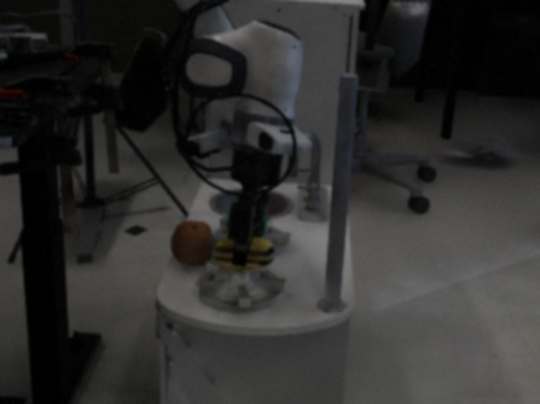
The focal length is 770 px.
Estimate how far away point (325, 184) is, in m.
1.646
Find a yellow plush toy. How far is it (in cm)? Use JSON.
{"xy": [223, 259], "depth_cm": 114.7}
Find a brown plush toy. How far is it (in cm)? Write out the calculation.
Pixel: (198, 238)
Opposite edges: (192, 221), (192, 265)
Size in the image = 265 - 221 = 44 px
Physical size: about 7.4 cm
Distance from the camera = focal length * physical size / size in the image = 770 * 7.4 / 44 = 129.5 cm
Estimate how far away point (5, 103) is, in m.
1.138
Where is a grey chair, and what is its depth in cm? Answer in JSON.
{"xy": [405, 40], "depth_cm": 267.9}
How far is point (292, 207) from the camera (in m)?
1.514
